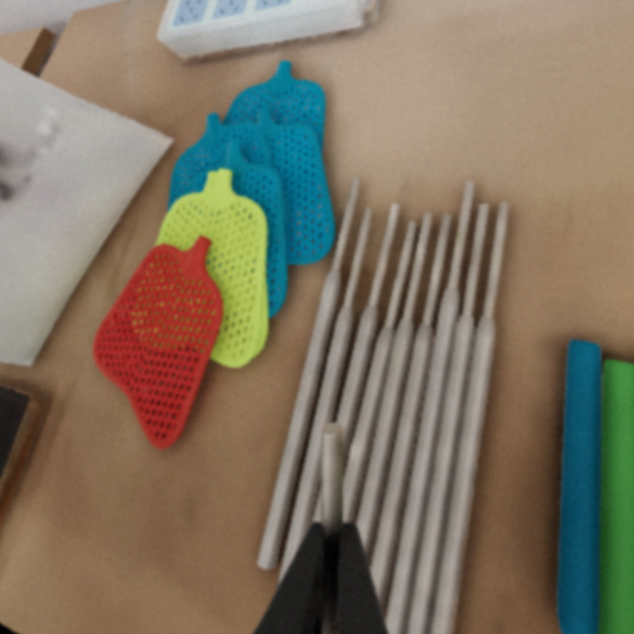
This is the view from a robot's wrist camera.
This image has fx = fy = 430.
Which sits further from the lens, point (216, 263) or the grey rod at pixel (412, 513)?
It would be point (216, 263).

Is it the case that point (185, 206) lies farther from the camera than point (591, 376)? Yes or no?
yes

Does point (223, 358) lie farther from the camera than point (402, 351)? Yes or no?
yes

Is point (341, 633) or is point (14, 103) the farther one from the camera?
The more distant is point (14, 103).

